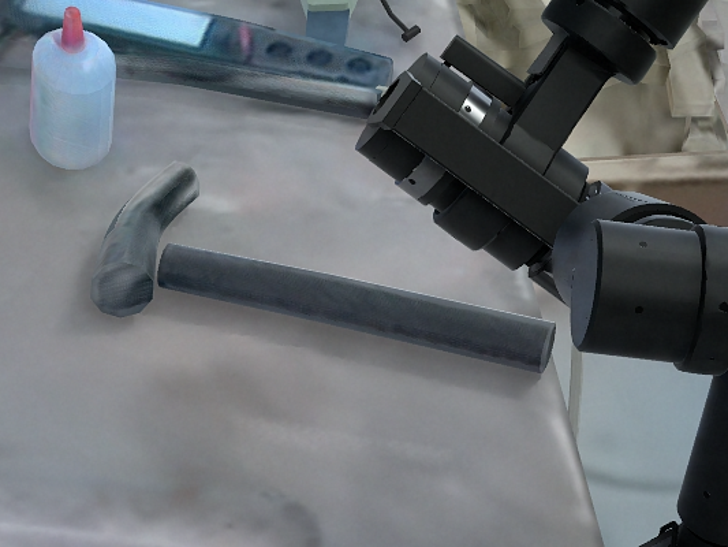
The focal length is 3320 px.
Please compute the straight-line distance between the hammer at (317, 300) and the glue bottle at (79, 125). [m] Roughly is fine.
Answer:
0.2 meters.
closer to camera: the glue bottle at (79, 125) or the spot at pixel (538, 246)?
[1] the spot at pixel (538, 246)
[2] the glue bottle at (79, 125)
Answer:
1
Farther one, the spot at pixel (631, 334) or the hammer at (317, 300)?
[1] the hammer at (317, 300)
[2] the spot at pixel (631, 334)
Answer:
1
